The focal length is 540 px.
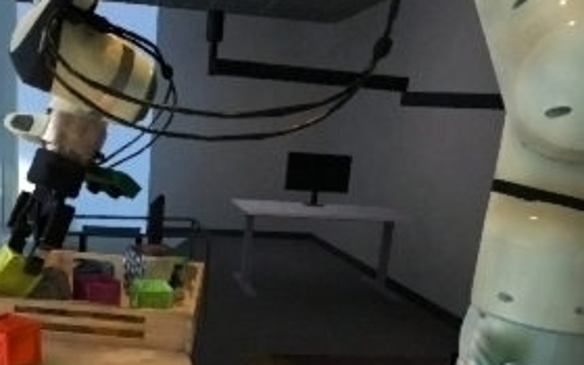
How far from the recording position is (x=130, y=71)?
645 millimetres

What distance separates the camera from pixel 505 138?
57.2 cm

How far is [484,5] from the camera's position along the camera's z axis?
0.512 metres

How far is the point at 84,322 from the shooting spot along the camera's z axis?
0.652 m

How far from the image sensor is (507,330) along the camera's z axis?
0.499 metres

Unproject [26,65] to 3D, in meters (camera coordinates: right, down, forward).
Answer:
(-0.304, -0.131, 0.584)

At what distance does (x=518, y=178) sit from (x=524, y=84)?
0.460 ft

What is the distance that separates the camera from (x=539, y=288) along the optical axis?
486 mm

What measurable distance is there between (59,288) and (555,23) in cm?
63.8

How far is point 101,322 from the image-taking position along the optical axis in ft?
2.147

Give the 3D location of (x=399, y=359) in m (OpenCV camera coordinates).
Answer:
(0.155, 0.275, 0.846)

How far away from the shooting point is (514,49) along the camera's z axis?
46.3cm
